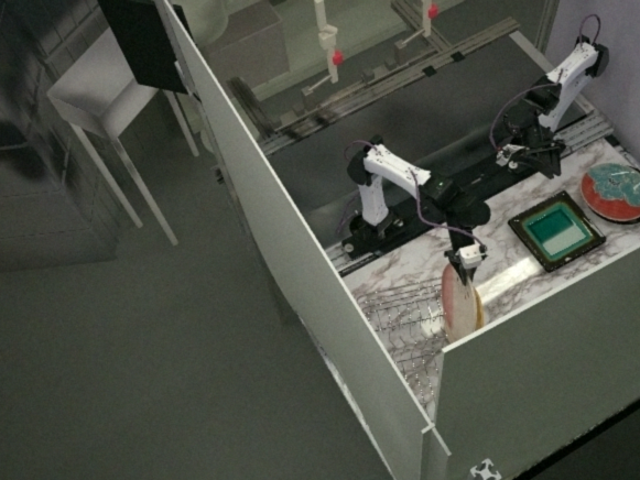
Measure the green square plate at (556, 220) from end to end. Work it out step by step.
Actual size ≈ 20.6 cm
Edge pixels: (537, 204), (578, 255)
Size in pixels = √((578 - 537)² + (255 - 204)²) = 65 px
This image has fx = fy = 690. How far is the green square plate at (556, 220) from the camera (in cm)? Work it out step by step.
Depth = focal length × actual size / size in pixels = 690 × 20.6 / 65 = 218.7 cm
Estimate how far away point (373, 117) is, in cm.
239.4
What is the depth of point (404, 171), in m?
1.680
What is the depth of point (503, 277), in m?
2.055
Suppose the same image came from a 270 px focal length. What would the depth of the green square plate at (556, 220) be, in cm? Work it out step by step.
Depth = focal length × actual size / size in pixels = 270 × 20.6 / 65 = 85.6 cm
